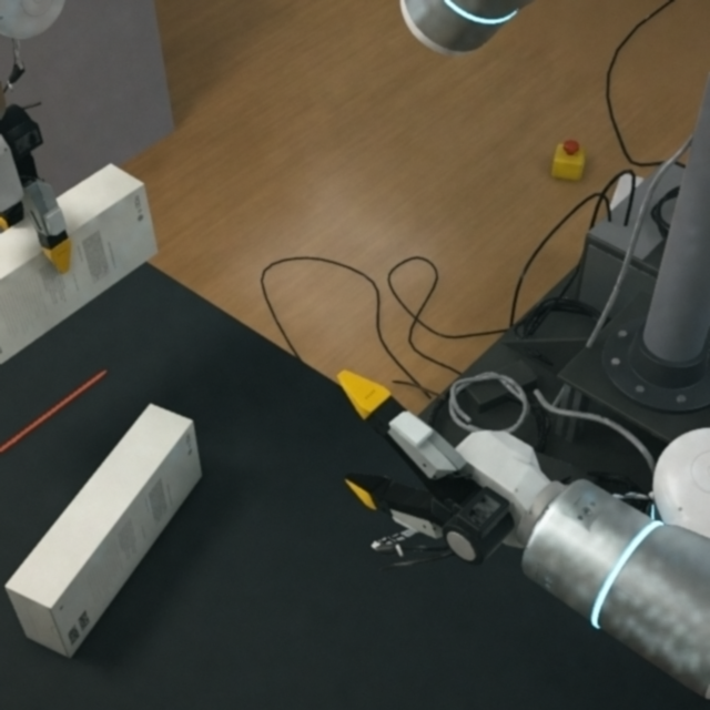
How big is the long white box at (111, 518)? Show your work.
Physical size ≈ 30.0 cm
Edges: (27, 636), (185, 417)
Apparent size = √((185 - 27)² + (636 - 417)²) = 270 px
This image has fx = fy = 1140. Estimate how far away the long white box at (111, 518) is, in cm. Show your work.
Distance from the camera = focal length × physical size / apparent size = 1140 × 30.0 / 270 = 126.7 cm
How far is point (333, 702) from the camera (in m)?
1.232
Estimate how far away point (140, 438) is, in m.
1.336
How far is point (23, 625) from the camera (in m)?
1.264
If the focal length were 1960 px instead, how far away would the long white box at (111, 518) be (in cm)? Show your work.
Distance from the camera = focal length × physical size / apparent size = 1960 × 30.0 / 270 = 217.8 cm
